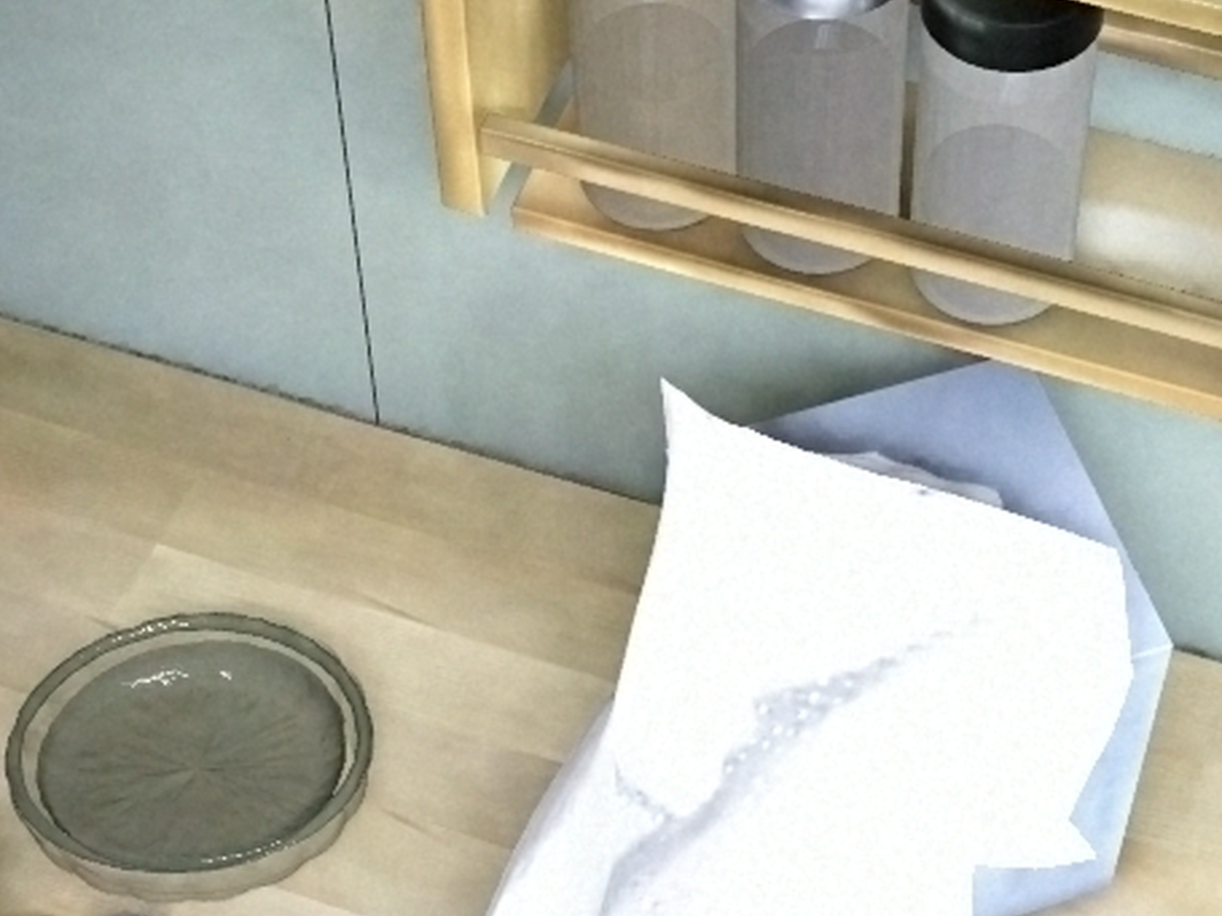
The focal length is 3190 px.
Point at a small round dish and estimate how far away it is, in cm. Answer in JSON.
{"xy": [173, 766], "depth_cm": 96.4}
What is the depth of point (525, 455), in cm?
105.9
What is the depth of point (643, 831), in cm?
81.5
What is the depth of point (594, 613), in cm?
100.9
